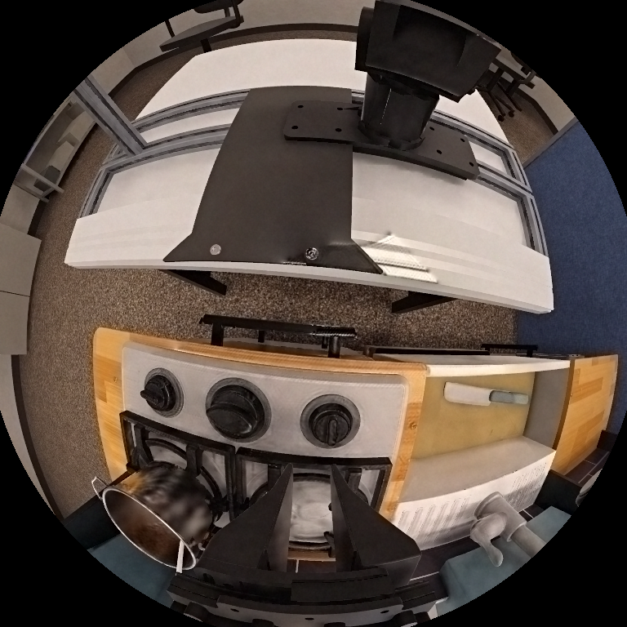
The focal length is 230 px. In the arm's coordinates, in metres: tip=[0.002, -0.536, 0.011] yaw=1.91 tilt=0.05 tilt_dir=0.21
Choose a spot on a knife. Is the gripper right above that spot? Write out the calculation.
Knife: pixel (455, 389)
Going straight down, the gripper lands at: (312, 435)
Gap right in the image ≈ 0.209 m
Gap up in the image ≈ -0.003 m
Image right, in the arm's axes = (cos(yaw), sin(yaw)) = (cos(1.91), sin(1.91)) = (-0.333, 0.943)
Image up, in the arm's axes = (-sin(yaw), cos(yaw)) = (-0.943, -0.333)
Move = gap right × image right + gap up × image up = 0.209 × (-0.333, 0.943) + (-0.003) × (-0.943, -0.333) = (-0.067, 0.198) m
Target = tip + move = (0.002, -0.536) + (-0.067, 0.198) = (-0.065, -0.338) m
Distance to move = √((-0.067)² + 0.198²) = 0.209 m
Lined up (within 0.02 m)? 0.209 ≥ 0.02, so no
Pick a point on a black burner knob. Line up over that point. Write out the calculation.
Black burner knob: pixel (227, 411)
Going straight down, the gripper lands at: (312, 435)
Gap right in the image ≈ -0.063 m
Gap up in the image ≈ 0.025 m
Image right, in the arm's axes = (cos(yaw), sin(yaw)) = (cos(1.91), sin(1.91)) = (-0.333, 0.943)
Image up, in the arm's axes = (-sin(yaw), cos(yaw)) = (-0.943, -0.333)
Move = gap right × image right + gap up × image up = -0.063 × (-0.333, 0.943) + 0.025 × (-0.943, -0.333) = (-0.003, -0.068) m
Target = tip + move = (0.002, -0.536) + (-0.003, -0.068) = (-0.001, -0.604) m
Distance to move = √((-0.003)² + (-0.068)²) = 0.068 m
Lined up already (within 0.02 m)? 0.068 ≥ 0.02, so no
